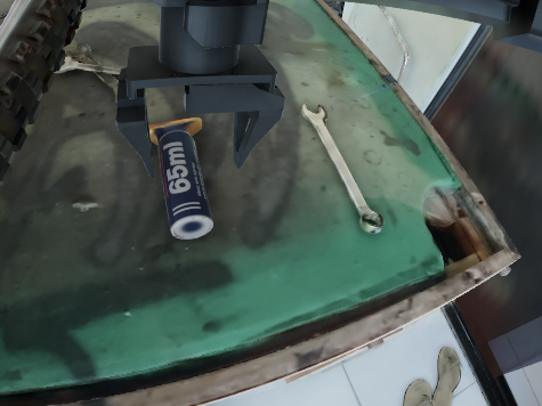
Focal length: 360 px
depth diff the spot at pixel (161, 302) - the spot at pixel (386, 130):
-0.179 meters.
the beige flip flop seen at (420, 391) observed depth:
1.010 meters.
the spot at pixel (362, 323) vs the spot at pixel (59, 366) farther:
The spot at pixel (362, 323).
